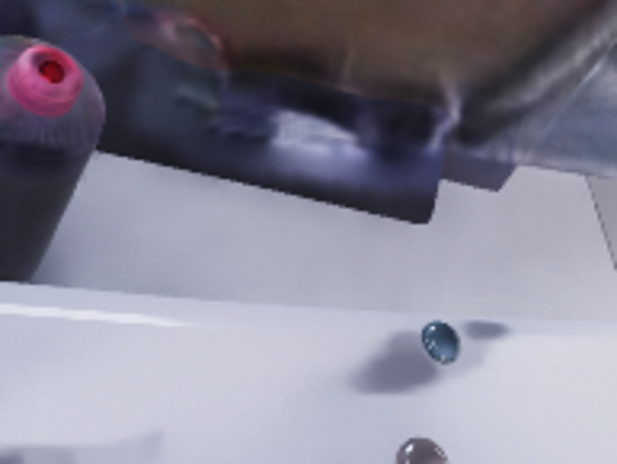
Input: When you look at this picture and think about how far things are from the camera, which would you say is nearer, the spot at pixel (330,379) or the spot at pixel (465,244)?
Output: The spot at pixel (330,379)
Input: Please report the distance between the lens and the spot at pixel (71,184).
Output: 0.482 m
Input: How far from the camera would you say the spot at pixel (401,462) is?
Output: 0.310 m
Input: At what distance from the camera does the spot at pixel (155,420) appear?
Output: 0.285 m
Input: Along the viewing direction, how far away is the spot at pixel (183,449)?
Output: 0.286 m
